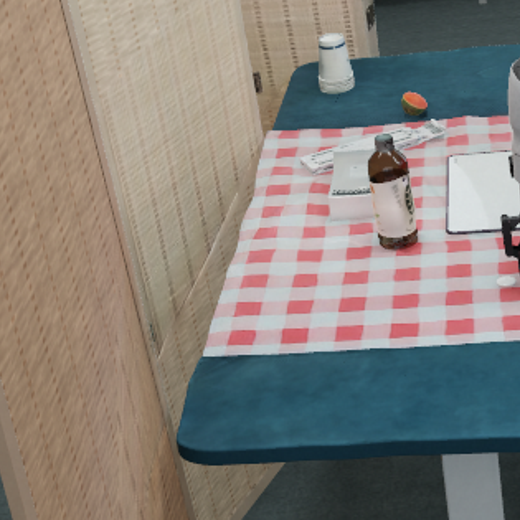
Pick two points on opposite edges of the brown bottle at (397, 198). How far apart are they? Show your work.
Real span ≈ 6.6 cm
Endpoints: (371, 202), (412, 196)
Span in the image = √((412 − 371)² + (202 − 196)²) = 41 px
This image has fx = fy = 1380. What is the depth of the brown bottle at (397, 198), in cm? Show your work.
Distance = focal length × real span ÷ span in the image = 1380 × 6.6 ÷ 41 = 222.1 cm
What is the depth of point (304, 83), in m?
2.965
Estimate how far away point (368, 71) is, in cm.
297.3
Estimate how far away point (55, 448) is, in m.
1.466
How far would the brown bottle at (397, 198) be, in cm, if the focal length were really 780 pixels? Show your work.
Distance = focal length × real span ÷ span in the image = 780 × 6.6 ÷ 41 = 125.6 cm
